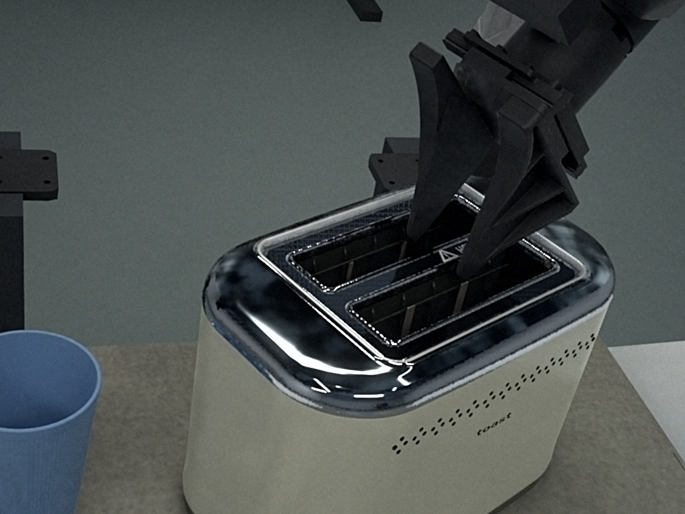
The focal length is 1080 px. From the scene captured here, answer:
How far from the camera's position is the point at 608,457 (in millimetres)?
772

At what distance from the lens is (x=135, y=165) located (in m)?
2.480

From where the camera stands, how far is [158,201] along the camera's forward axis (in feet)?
7.789

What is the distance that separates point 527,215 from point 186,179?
190.2cm

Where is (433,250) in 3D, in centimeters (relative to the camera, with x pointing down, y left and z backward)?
(-0.4, -5.4, -63.7)

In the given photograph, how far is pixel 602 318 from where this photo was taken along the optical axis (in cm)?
65.5

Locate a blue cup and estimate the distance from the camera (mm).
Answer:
[6, 401], 634 mm

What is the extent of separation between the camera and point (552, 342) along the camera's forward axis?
2.019 ft

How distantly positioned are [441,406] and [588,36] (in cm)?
21.4

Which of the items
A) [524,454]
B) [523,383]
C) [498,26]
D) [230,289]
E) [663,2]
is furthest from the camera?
[498,26]

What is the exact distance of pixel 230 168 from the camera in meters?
2.534

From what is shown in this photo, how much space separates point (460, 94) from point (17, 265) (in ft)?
1.580

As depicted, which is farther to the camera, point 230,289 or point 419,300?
point 419,300

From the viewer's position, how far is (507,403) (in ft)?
2.030

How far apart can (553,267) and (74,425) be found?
11.43 inches

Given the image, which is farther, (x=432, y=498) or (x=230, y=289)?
(x=432, y=498)

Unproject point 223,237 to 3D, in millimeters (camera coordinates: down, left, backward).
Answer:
(-41, 255, -2301)

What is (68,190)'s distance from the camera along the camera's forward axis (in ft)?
7.722
